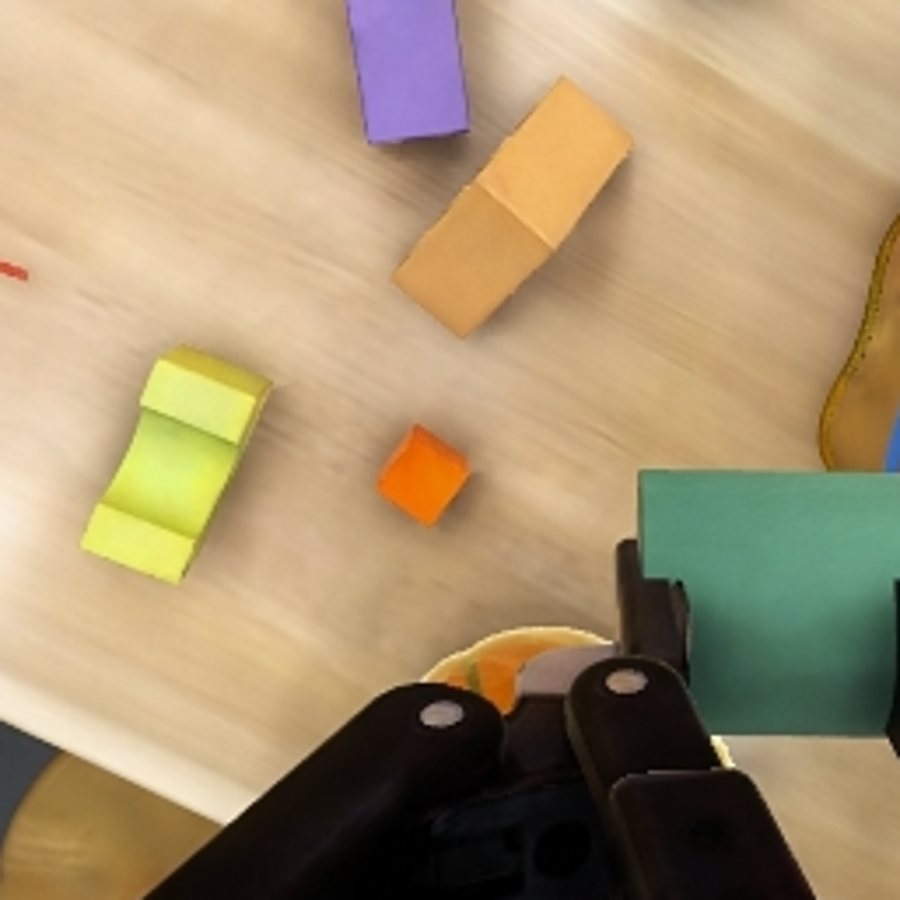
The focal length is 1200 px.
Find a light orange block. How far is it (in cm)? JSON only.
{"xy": [562, 145], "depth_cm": 43.3}
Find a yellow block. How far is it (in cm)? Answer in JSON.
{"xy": [134, 527], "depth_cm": 42.8}
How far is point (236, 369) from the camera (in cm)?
45.4
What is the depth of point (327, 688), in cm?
48.3
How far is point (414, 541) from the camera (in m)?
0.476
